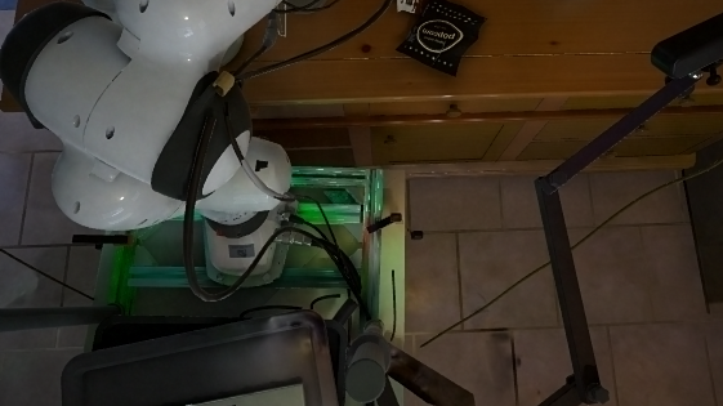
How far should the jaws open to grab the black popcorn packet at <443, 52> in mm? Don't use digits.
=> One hundred sixteen millimetres.
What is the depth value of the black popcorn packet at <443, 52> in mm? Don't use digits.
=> One thousand one hundred twenty-one millimetres.
